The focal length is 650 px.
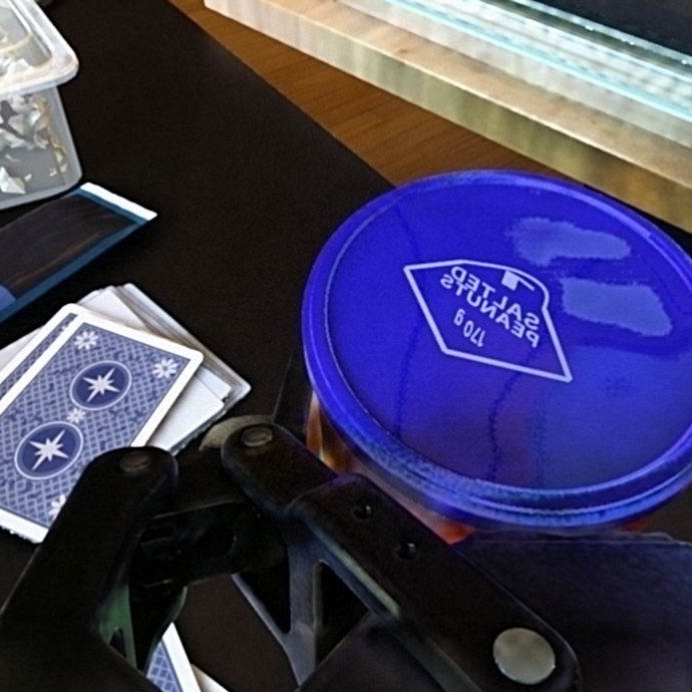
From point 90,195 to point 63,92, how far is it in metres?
0.13

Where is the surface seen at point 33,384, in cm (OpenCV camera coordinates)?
(-12.5, 1.3, 28.1)

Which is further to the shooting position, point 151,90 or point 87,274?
point 151,90

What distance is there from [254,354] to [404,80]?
0.729 feet

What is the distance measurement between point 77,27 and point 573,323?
491 millimetres

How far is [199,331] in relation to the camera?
1.014 ft

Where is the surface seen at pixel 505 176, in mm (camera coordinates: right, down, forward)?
(39, -42, 154)

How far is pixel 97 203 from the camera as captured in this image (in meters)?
0.34

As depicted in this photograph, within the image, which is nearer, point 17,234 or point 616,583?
point 616,583

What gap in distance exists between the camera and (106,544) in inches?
3.71

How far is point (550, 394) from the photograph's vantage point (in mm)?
121

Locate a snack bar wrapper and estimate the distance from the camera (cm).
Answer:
[12,283], 30.2 cm

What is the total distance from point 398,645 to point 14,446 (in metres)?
0.23

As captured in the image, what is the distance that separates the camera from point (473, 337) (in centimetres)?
12.9

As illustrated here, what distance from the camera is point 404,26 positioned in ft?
1.39

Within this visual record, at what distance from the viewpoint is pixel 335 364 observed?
0.12 m

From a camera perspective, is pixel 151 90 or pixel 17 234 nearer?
pixel 17 234

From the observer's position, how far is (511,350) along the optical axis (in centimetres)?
12.7
